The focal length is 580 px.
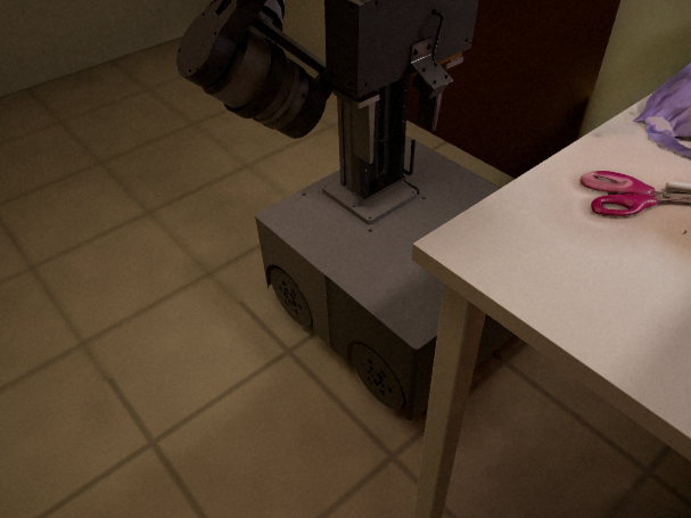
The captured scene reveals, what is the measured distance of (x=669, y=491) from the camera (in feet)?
4.112

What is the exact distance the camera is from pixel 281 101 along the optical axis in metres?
0.560

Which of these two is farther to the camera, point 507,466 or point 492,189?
point 492,189

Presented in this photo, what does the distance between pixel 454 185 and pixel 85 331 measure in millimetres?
1090

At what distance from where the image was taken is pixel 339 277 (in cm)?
130.0

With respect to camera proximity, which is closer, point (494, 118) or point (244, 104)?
point (244, 104)

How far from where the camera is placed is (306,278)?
1.394 metres

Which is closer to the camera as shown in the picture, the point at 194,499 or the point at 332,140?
the point at 194,499

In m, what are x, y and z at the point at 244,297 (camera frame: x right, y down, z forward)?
(-0.296, 0.113, 1.697)

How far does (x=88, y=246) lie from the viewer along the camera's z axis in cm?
187.7

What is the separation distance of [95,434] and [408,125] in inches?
62.86

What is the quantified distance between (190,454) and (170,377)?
0.772ft

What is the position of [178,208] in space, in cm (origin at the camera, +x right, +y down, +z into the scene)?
(-57.5, -17.2, 200.3)

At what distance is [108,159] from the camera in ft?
7.318

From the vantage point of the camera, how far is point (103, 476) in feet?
4.313

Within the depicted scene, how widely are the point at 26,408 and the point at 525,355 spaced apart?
1.274 meters

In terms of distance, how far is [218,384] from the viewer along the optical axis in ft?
4.869
